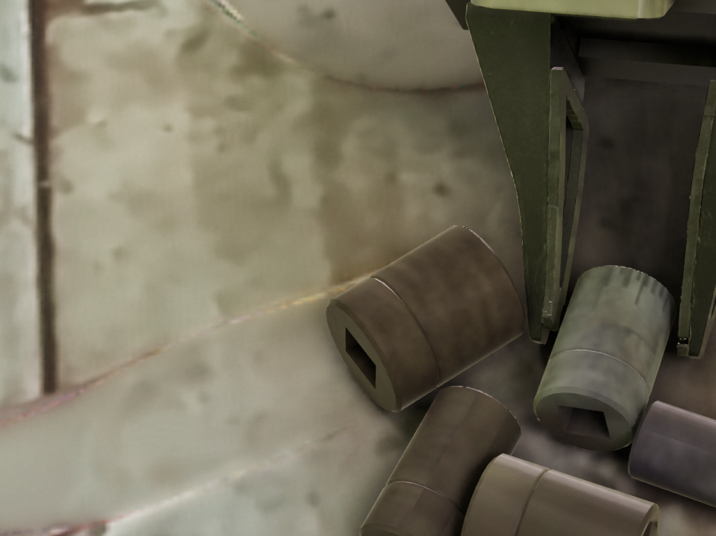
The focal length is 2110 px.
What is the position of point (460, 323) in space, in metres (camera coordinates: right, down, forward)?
(0.024, 0.013, 0.499)

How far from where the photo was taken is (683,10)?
19.22 inches

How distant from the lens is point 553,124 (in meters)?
0.498

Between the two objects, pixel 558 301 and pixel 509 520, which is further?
pixel 558 301

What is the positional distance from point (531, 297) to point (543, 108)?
0.046 metres

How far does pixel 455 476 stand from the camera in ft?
1.575

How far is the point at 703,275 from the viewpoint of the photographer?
49.8cm

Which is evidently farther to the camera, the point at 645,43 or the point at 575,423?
the point at 645,43

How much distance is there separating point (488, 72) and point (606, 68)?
60 mm

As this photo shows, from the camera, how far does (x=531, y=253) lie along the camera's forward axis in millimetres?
507

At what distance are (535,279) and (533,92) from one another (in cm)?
4.6

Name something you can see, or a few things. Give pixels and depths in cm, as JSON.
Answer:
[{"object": "grey socket", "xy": [597, 344], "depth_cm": 49.3}]

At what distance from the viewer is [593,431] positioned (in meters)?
0.500

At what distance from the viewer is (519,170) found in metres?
0.503

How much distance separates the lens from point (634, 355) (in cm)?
49.4

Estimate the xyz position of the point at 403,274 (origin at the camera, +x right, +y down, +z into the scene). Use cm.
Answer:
(1.1, 0.2, 50.2)
